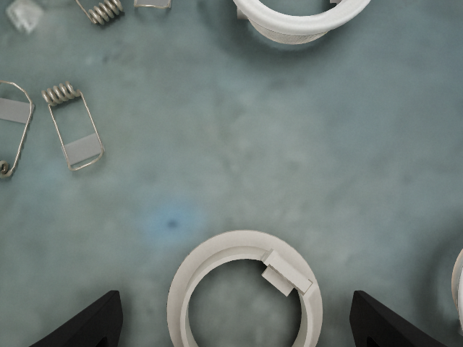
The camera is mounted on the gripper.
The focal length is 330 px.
Which way is the white housing at pixel (327, 20) from the gripper, left or right? Reply in plain English. The white housing at pixel (327, 20) lies to the gripper's right.
If the end effector should aim straight at the metal spring clip at pixel (77, 155), what in-plane move is needed? No need to be exact. Reply in plain English. To face the metal spring clip at pixel (77, 155) head-on, the hand should translate 7 cm left and 4 cm up.
Does the loose spring clip at pixel (19, 110) lie closer than 5 cm to the tips of the claw? no
Test item: indicate whether the point at (138, 100) is located left or right of the gripper. Reply in plain English. For alignment with the point at (138, 100), the direction of travel is left.
